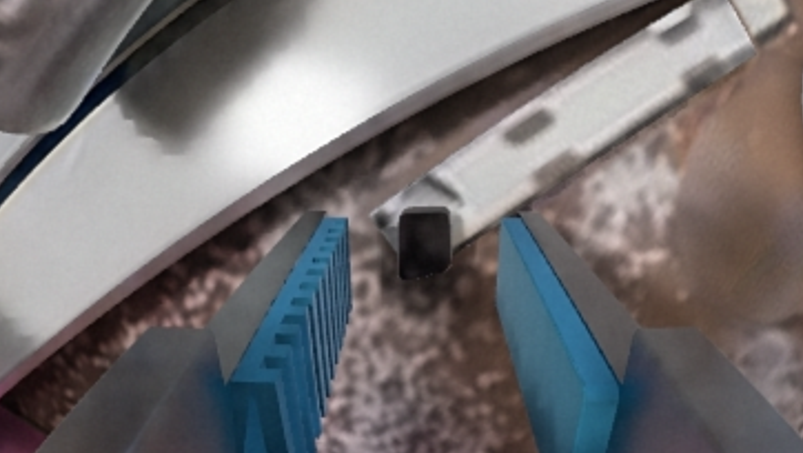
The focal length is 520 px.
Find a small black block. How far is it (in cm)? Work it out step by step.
Location: (413, 225)
Edges: (424, 207), (424, 277)
Size in the image = 277 - 207 = 70 px
Real size ≈ 1.3 cm
Distance from the camera = focal length × real size / size in the image = 520 × 1.3 / 70 = 9.7 cm
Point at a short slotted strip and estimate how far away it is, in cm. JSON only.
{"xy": [666, 69], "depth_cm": 8.7}
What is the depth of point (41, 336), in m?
0.097
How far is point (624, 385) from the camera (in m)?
0.039
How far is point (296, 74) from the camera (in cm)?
8.0
